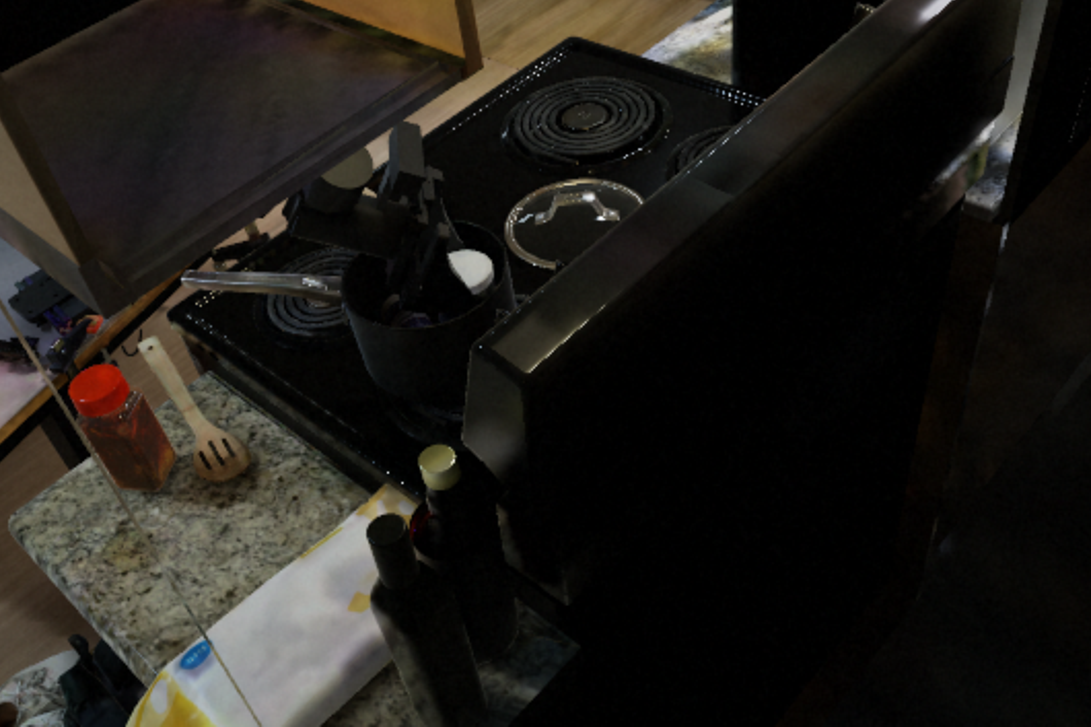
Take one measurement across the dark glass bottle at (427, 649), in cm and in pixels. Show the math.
Real span ≈ 6.2 cm
Edges: (395, 663), (467, 634)
Apparent span = √((467 − 395)² + (663 − 634)²) = 78 px
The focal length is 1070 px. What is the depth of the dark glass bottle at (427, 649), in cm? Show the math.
Distance from the camera = focal length × real span ÷ apparent span = 1070 × 6.2 ÷ 78 = 85.1 cm
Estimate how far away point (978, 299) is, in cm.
139.5
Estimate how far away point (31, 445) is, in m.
2.511
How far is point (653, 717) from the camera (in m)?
1.284
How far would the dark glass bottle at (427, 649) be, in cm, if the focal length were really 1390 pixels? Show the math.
Distance from the camera = focal length × real span ÷ apparent span = 1390 × 6.2 ÷ 78 = 110.5 cm
